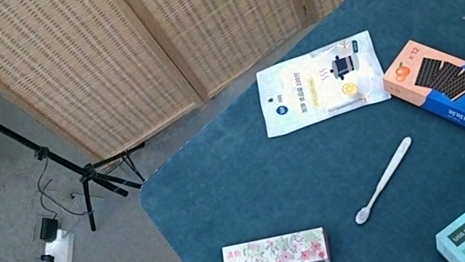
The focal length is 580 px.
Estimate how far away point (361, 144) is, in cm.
114.6
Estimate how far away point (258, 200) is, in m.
1.180
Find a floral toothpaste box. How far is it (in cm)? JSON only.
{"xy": [238, 258], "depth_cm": 111.1}
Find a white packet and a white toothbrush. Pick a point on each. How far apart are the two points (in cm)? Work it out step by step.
White packet: at (284, 103), depth ≈ 122.8 cm
White toothbrush: at (363, 215), depth ≈ 107.4 cm
Difference in the image plane ≈ 26.1 cm
Depth difference = 122.8 - 107.4 = 15.4 cm
Straight-line distance = sqrt(difference in the image plane^2 + depth difference^2) = sqrt(26.1^2 + 15.4^2) = 30.3 cm
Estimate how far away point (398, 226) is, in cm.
105.9
